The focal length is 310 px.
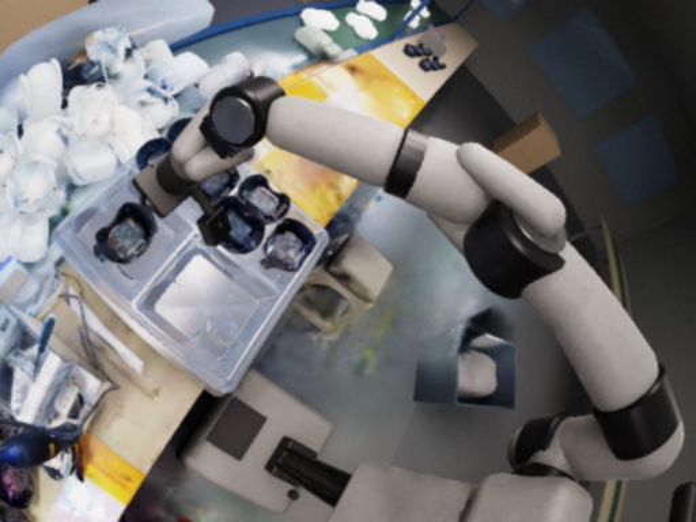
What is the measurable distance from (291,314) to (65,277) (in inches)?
42.72

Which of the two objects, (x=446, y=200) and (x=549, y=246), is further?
(x=446, y=200)

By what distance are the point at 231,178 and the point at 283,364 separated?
1.009 metres

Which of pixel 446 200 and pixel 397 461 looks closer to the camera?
pixel 446 200

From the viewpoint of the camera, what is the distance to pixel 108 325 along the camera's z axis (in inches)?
17.32

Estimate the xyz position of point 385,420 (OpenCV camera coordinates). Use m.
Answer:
(0.197, 0.842, 1.506)

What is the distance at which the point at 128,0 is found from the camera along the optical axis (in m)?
0.513

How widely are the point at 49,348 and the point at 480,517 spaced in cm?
58.2

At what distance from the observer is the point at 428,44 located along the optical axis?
1594 mm

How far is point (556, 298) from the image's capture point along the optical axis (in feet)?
0.723

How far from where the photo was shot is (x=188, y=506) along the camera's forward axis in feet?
2.903

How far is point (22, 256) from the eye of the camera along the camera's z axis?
0.325 meters

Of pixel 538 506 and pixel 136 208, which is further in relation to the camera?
pixel 136 208

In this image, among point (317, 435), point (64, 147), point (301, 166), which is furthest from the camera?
point (317, 435)

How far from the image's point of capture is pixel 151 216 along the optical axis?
0.428 meters

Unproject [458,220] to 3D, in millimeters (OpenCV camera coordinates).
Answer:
(100, -36, 269)

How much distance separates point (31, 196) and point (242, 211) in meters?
0.380

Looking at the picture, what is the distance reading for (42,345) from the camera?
24.7 centimetres

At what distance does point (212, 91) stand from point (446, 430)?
6.679ft

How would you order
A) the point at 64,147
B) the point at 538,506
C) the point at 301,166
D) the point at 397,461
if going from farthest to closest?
the point at 397,461 > the point at 301,166 > the point at 64,147 > the point at 538,506

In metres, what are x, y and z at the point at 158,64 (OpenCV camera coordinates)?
(-0.470, -0.486, 0.573)

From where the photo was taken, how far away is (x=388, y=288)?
1812 mm

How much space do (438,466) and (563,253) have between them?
188.0 cm
